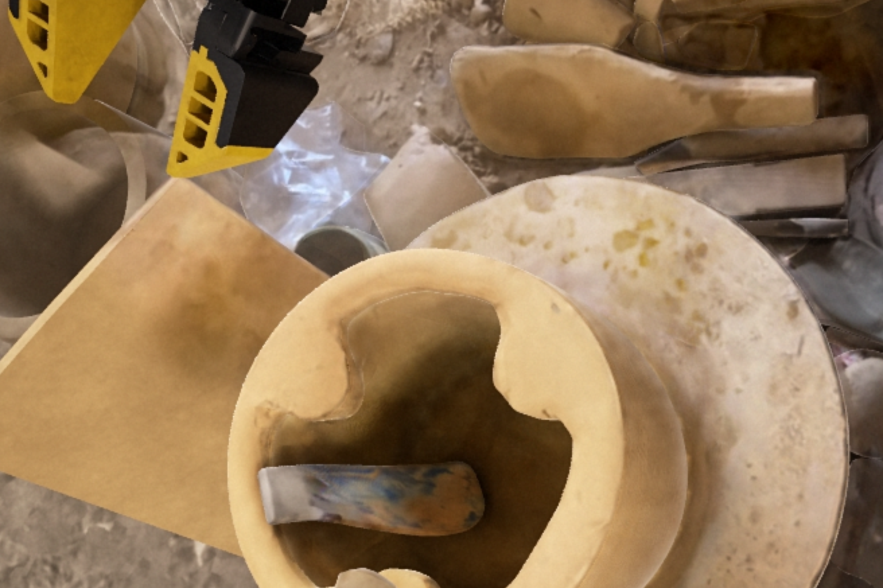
grip width for the tan wooden paddle at (578,102) (mm) = 98
the tan wooden paddle at (578,102) camera depth (mm) = 1027
